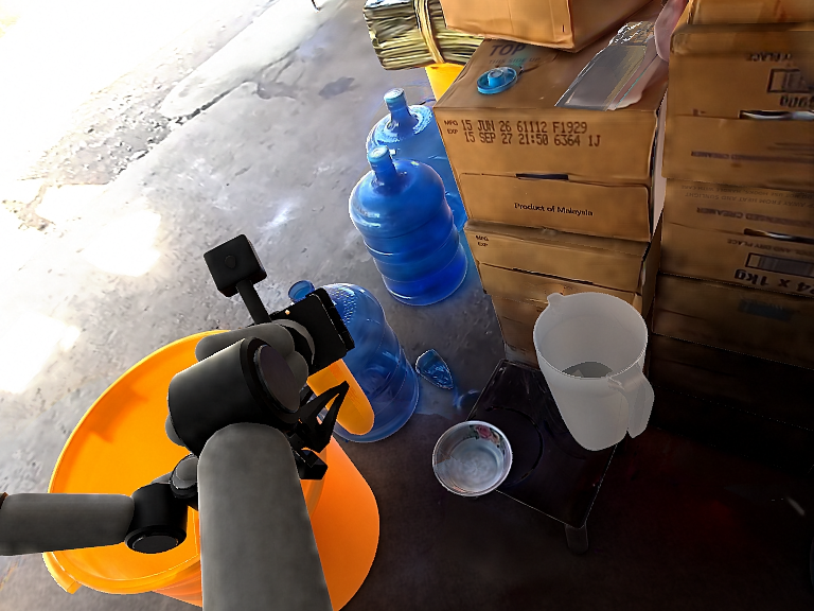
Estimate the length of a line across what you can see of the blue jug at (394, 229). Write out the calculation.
Real span ≈ 25.4 cm
Endpoints: (364, 245), (447, 203)
Apparent span = √((447 − 364)² + (245 − 203)²) = 93 px
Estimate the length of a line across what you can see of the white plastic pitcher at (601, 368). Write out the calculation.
Real span ≈ 14.8 cm
Endpoints: (543, 375), (643, 364)
Apparent span = √((643 − 543)² + (375 − 364)²) = 101 px
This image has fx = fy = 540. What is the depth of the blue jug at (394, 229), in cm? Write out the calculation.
Depth = focal length × real span / apparent span = 540 × 25.4 / 93 = 147.5 cm
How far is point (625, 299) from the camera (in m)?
0.89
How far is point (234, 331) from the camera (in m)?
0.41
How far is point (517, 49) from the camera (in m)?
0.84
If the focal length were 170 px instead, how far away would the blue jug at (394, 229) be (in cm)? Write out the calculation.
Depth = focal length × real span / apparent span = 170 × 25.4 / 93 = 46.4 cm
